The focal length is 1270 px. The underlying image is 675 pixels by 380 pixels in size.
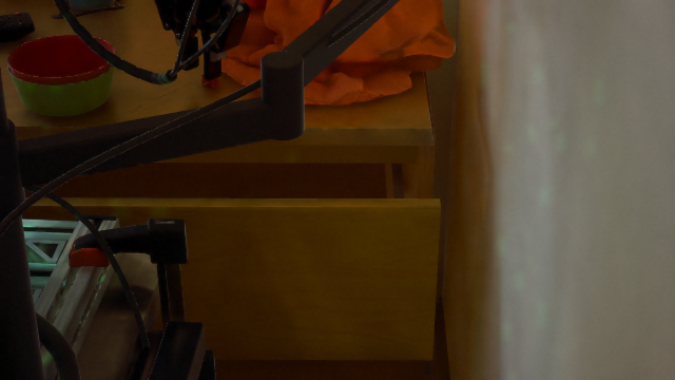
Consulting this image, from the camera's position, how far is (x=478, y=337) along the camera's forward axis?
1.543 metres

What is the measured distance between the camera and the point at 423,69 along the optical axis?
59.62 inches

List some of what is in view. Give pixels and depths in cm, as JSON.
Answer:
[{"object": "black remote control", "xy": [23, 27], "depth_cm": 157.7}, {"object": "green bowl", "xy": [62, 94], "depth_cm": 138.3}, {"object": "red bowl", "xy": [74, 68], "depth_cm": 148.2}]

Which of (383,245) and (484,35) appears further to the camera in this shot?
(484,35)

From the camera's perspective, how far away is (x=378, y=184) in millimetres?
1723

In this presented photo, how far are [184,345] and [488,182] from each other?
48.4cm

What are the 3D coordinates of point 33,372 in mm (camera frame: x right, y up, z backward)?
(-180, -108, -752)

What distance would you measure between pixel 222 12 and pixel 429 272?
362 mm

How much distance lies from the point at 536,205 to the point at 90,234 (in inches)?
15.50

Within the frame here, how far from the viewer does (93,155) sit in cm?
70.7

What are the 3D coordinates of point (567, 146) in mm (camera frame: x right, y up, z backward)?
(168, 32, -927)

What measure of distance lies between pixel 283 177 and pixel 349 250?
0.392 metres

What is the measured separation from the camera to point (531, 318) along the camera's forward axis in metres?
1.105

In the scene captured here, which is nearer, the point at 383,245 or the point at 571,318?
the point at 571,318

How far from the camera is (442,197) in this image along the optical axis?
2.036 meters

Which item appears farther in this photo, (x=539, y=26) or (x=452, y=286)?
(x=452, y=286)

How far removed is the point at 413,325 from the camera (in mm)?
1413

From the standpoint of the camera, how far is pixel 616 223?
0.758 m
